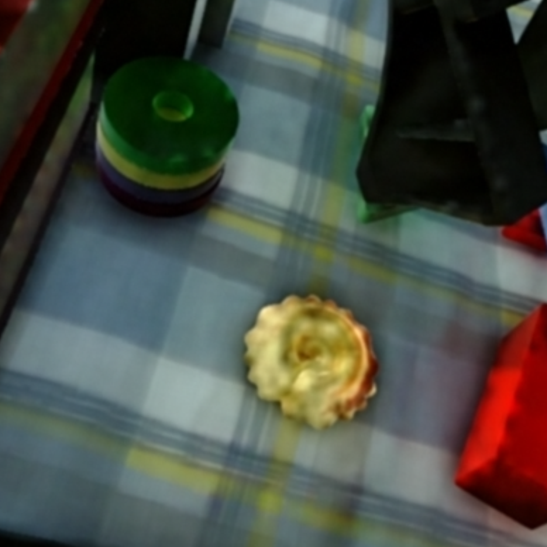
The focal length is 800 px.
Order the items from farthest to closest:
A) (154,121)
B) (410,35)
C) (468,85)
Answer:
(154,121), (410,35), (468,85)

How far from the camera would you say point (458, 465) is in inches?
10.04

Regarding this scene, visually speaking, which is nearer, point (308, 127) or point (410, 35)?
point (410, 35)

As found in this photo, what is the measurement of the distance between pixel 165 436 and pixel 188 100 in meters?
0.106

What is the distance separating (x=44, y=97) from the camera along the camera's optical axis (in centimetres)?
22.8

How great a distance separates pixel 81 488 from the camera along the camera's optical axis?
8.80 inches

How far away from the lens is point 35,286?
0.249 meters

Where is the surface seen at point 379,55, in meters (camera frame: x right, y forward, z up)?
(0.046, 0.343, 0.095)

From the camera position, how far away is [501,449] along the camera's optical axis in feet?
0.757

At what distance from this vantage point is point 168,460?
0.234 metres

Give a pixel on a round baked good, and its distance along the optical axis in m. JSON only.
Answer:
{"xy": [292, 368], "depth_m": 0.247}

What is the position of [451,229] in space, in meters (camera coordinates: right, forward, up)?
(0.068, 0.304, 0.017)

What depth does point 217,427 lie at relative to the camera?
242 mm

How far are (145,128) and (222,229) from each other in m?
0.047

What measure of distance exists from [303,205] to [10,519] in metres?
0.142

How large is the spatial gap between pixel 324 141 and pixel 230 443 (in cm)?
12.6

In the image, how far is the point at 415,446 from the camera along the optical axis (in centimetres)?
25.6

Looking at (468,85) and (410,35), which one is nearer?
(468,85)

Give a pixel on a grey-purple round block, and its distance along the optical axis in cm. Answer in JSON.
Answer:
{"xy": [136, 186], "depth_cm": 26.0}

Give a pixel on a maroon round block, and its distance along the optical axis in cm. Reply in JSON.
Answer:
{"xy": [169, 210], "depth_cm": 27.0}
